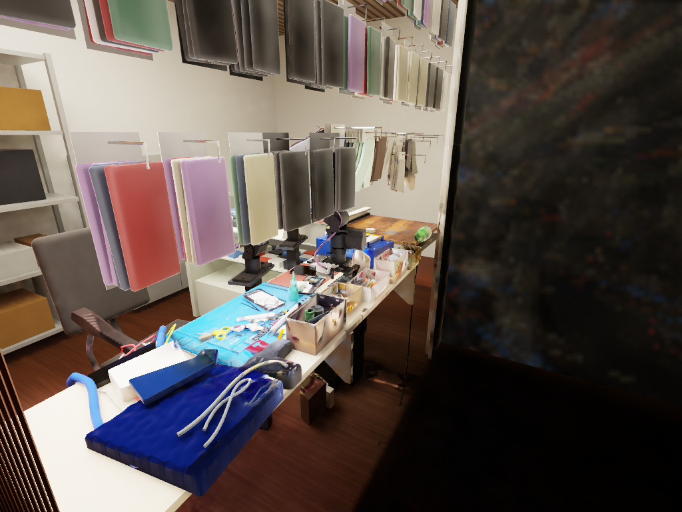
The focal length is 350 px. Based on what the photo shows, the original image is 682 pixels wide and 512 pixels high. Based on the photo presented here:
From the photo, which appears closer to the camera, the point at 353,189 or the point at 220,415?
the point at 220,415

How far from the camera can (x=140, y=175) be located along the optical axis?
0.450 m

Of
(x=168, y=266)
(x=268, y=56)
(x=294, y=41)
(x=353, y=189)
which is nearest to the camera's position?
(x=168, y=266)

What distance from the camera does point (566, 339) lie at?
204.2 centimetres

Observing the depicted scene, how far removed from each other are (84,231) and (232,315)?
0.999m

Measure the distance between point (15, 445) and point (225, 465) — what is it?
0.992ft

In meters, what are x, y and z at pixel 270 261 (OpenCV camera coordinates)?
(-0.471, 0.038, 2.342)

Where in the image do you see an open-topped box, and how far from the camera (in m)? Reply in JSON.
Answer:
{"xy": [313, 335], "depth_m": 0.918}

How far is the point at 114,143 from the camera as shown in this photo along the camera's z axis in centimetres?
45.2

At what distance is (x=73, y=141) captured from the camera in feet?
1.394

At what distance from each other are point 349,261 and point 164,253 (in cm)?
84.6

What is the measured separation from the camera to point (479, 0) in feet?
5.844

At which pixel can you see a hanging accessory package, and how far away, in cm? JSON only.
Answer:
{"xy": [399, 164], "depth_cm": 149.8}

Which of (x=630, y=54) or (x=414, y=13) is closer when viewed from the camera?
(x=414, y=13)

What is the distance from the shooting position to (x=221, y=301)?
8.519 ft

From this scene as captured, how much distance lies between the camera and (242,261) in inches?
96.35

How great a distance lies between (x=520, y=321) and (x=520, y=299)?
0.144m

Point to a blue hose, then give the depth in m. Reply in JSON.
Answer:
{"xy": [97, 417], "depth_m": 0.712}

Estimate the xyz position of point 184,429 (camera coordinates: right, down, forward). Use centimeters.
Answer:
(-28.1, 31.1, 63.5)

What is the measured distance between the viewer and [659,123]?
5.221 ft

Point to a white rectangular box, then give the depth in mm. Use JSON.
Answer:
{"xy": [129, 381], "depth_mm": 766}
